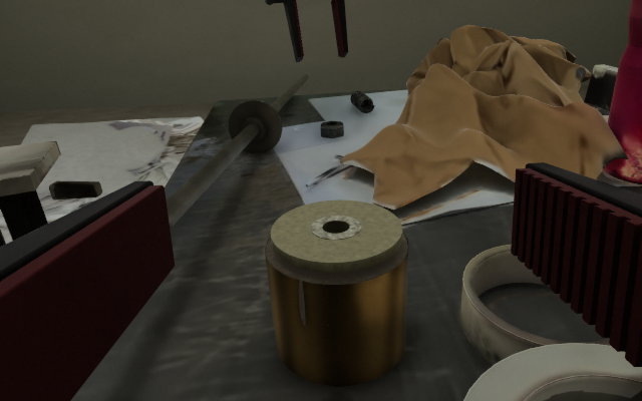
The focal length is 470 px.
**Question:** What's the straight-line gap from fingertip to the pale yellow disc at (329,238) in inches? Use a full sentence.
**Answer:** Right now, the pale yellow disc at (329,238) is 4.0 in from the gripper tips.

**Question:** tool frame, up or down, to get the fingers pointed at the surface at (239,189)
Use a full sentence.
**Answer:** In the end effector's frame, the vertical direction toward the surface at (239,189) is down.

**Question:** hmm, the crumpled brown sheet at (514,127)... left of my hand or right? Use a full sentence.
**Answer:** To grasp the crumpled brown sheet at (514,127), the jaws have to slide right.

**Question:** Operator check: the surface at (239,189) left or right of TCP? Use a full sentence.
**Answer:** Relative to the end effector, the surface at (239,189) falls on the left.

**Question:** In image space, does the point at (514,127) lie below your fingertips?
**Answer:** No.

